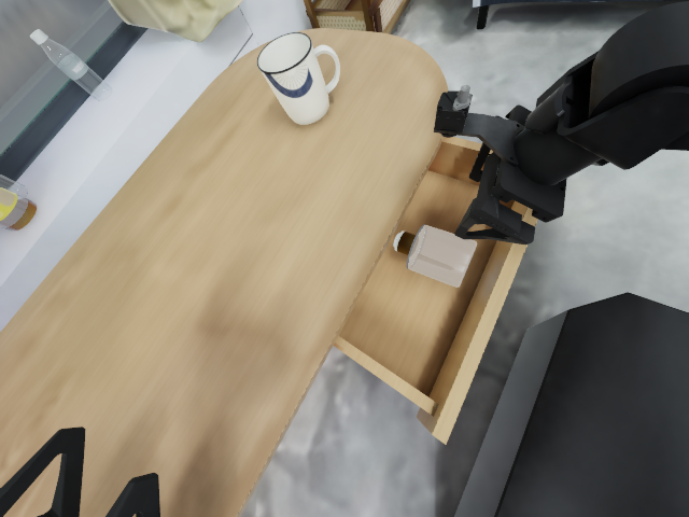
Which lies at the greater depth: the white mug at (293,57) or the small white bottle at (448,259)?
the white mug
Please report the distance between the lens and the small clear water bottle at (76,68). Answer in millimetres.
742 mm
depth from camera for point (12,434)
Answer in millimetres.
377 mm
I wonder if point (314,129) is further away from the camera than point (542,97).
yes
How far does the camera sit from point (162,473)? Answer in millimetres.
302 mm
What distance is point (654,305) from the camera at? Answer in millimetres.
407 mm
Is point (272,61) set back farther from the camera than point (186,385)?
yes
